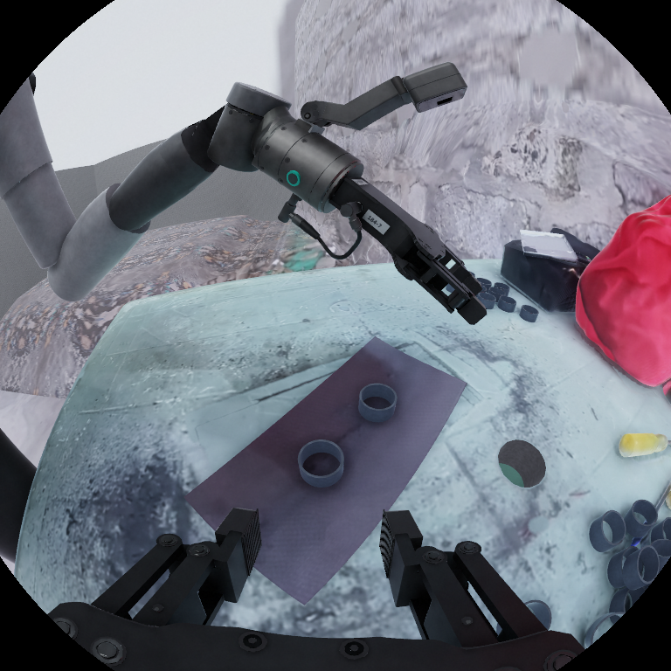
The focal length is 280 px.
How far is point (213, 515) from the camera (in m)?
0.137
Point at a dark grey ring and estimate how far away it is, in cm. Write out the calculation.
Position in the image: (374, 415)
Edge pixels: (359, 401), (395, 404)
Apparent span = √((395 - 359)² + (404 - 401)²) = 36 px
Real span ≈ 2.8 cm
Distance from the camera = focal length × real span / apparent span = 280 × 2.8 / 36 = 21.8 cm
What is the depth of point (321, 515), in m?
0.145
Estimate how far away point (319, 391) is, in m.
0.231
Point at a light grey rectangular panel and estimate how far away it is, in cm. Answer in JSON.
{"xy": [549, 241], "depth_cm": 38.6}
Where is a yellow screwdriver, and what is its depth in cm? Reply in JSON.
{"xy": [626, 444], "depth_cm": 13.5}
